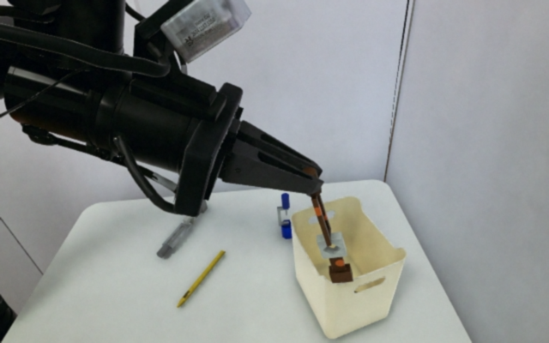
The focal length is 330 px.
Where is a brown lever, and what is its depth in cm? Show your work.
Pixel: (336, 254)
Endpoints: (316, 240), (341, 233)
Apparent size = sqrt((341 - 316)^2 + (240 - 233)^2) = 26 px
Physical size: about 2.2 cm
Distance from the camera = focal length * physical size / apparent size = 330 * 2.2 / 26 = 27.9 cm
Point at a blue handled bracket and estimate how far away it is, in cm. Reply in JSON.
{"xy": [284, 226], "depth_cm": 53.9}
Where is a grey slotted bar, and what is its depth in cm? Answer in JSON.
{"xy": [190, 224], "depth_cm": 58.1}
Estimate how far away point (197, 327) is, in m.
0.44
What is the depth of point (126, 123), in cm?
20.9
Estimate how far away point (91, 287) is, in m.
0.50
